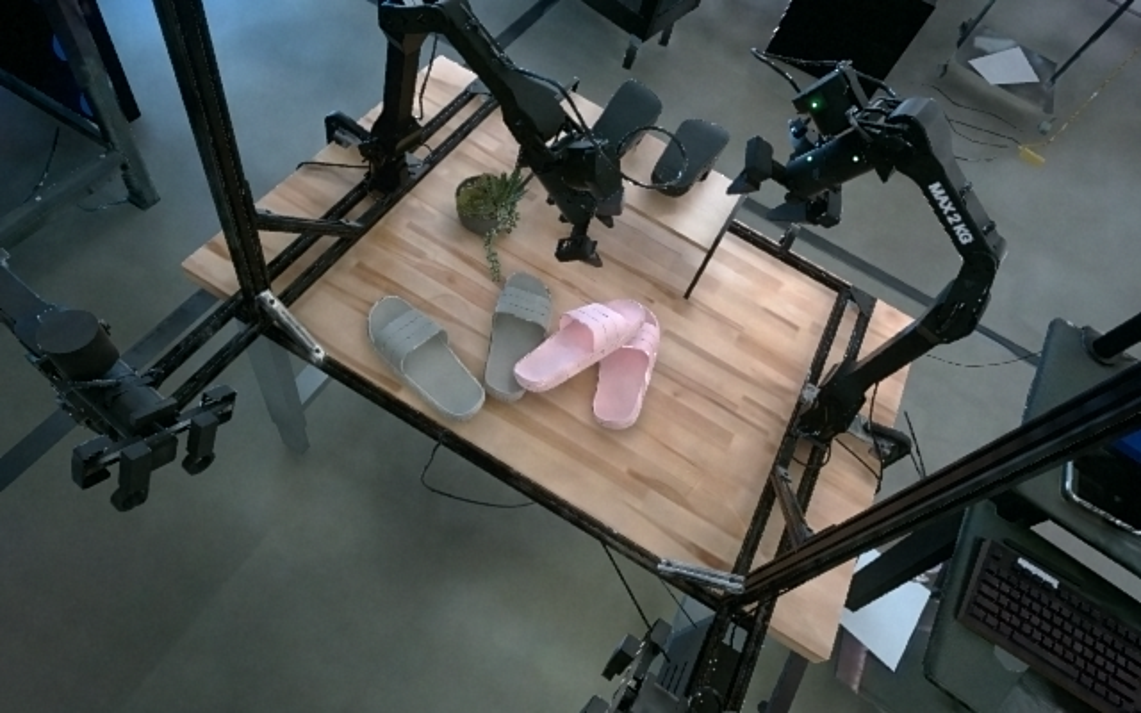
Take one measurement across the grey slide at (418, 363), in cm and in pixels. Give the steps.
Real size ≈ 10.7 cm
Edges: (403, 381), (447, 334)
Size in pixels = √((447 - 403)² + (381 - 334)²) = 64 px
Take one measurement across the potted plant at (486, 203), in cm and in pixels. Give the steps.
Real size ≈ 12.2 cm
Edges: (456, 209), (522, 198)
Size in pixels = √((522 - 456)² + (209 - 198)²) = 67 px
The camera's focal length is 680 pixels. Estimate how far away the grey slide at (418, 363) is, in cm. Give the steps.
Depth = focal length · real size / size in pixels = 680 · 10.7 / 64 = 113.7 cm
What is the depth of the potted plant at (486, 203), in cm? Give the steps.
Depth = focal length · real size / size in pixels = 680 · 12.2 / 67 = 123.8 cm
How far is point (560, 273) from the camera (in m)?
1.296
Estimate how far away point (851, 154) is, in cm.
84.2
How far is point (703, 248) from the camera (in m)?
1.215
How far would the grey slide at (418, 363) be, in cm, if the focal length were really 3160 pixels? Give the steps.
Depth = focal length · real size / size in pixels = 3160 · 10.7 / 64 = 528.3 cm
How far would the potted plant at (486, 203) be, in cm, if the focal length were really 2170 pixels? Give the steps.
Depth = focal length · real size / size in pixels = 2170 · 12.2 / 67 = 395.1 cm
